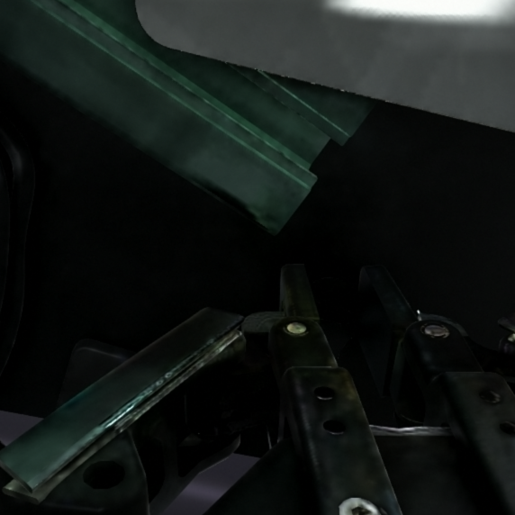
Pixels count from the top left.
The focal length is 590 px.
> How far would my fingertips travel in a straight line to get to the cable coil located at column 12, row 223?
I'd put it at 95 mm.
